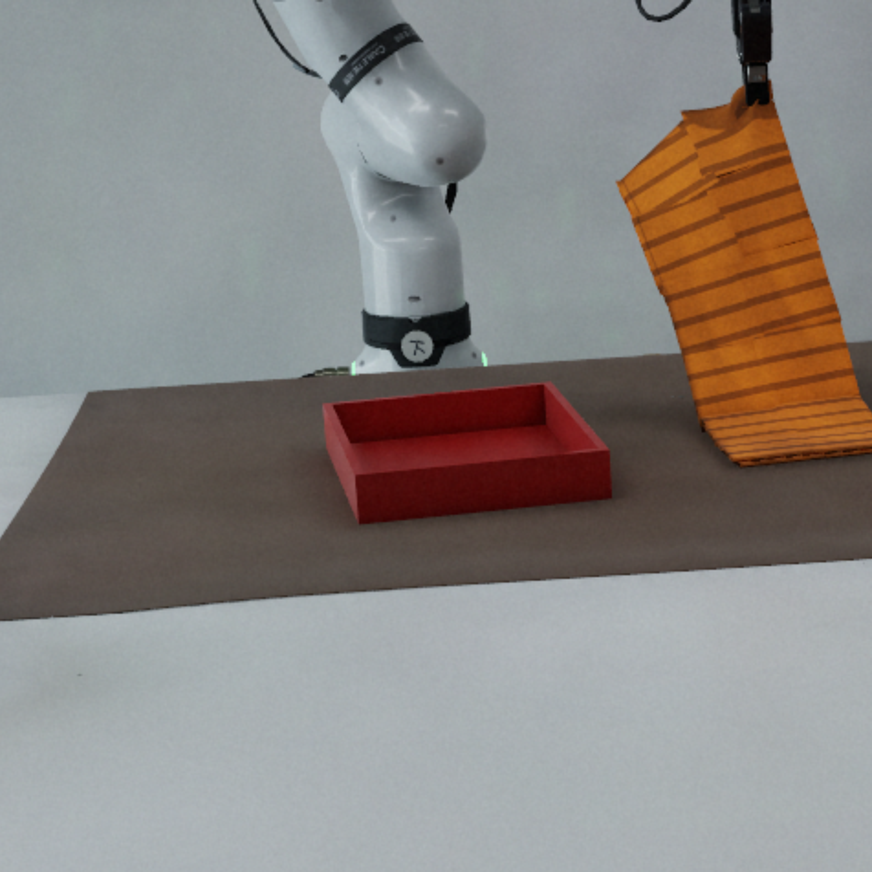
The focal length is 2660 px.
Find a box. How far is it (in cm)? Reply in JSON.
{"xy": [420, 447], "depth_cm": 244.5}
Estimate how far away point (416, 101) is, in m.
2.74
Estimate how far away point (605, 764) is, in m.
1.64
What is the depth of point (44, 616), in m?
2.02
